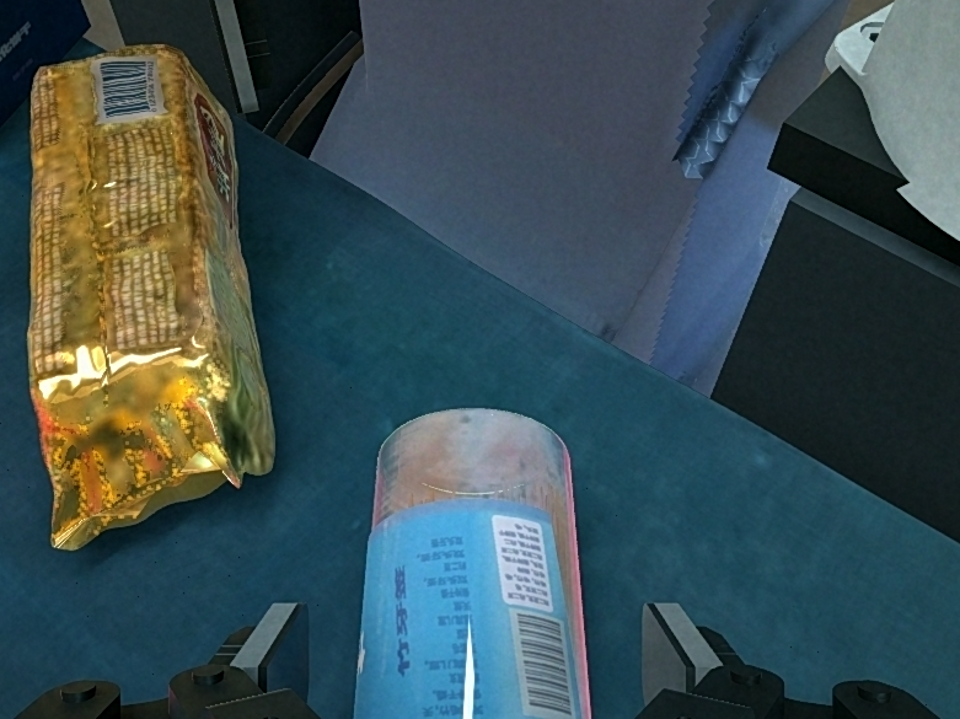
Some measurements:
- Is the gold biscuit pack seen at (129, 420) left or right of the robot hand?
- left
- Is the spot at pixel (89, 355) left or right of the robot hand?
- left
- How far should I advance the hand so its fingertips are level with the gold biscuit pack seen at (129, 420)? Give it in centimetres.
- 3.9 cm
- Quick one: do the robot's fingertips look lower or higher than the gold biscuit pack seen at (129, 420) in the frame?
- lower
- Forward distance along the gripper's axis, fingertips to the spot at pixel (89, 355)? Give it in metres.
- 0.036 m
